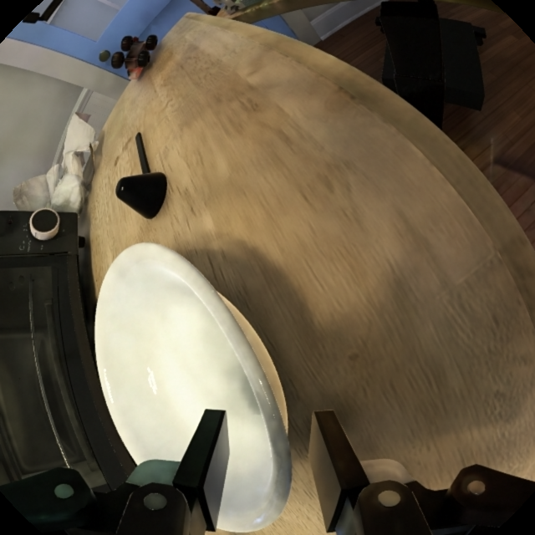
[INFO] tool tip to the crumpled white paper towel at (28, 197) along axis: 14.6 cm
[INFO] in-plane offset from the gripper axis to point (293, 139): right 1.1 cm / up 11.5 cm
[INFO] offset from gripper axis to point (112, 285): left 8.1 cm / up 4.9 cm
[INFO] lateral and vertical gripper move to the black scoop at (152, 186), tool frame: left 7.7 cm / up 11.3 cm
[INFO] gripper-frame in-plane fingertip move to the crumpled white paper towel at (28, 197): left 35.8 cm / up 16.7 cm
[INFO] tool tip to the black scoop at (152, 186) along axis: 6.8 cm
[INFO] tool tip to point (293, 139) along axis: 2.2 cm
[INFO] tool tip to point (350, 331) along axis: 0.9 cm
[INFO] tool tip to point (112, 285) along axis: 3.5 cm
